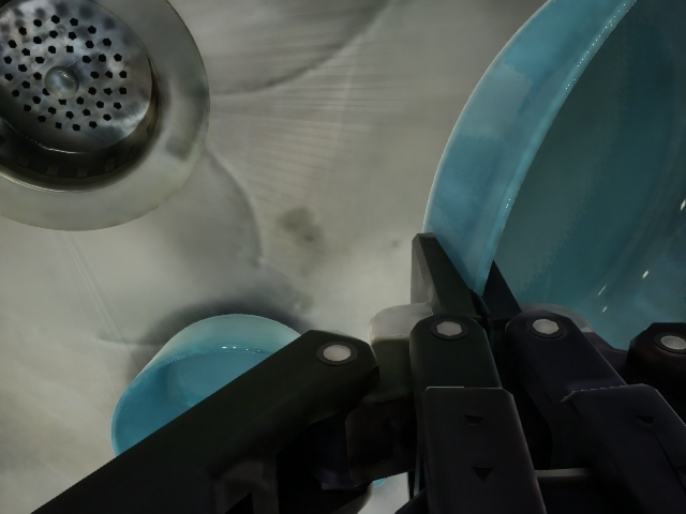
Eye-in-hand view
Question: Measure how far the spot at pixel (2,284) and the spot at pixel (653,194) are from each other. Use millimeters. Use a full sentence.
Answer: Taking depth into account, the spot at pixel (2,284) and the spot at pixel (653,194) are 257 mm apart.

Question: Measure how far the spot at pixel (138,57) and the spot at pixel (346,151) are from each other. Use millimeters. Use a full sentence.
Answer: Taking depth into account, the spot at pixel (138,57) and the spot at pixel (346,151) are 88 mm apart.

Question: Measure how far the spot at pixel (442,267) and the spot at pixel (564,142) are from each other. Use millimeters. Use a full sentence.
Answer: Taking depth into account, the spot at pixel (442,267) and the spot at pixel (564,142) are 68 mm apart.

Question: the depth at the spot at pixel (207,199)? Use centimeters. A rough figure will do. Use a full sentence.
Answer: In camera coordinates, the spot at pixel (207,199) has a depth of 33 cm.

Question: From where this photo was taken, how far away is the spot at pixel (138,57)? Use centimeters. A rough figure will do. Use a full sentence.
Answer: The spot at pixel (138,57) is at a depth of 32 cm.

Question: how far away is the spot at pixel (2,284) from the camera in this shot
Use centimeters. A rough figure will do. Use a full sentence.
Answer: Relative to the camera, the spot at pixel (2,284) sits at a depth of 34 cm.

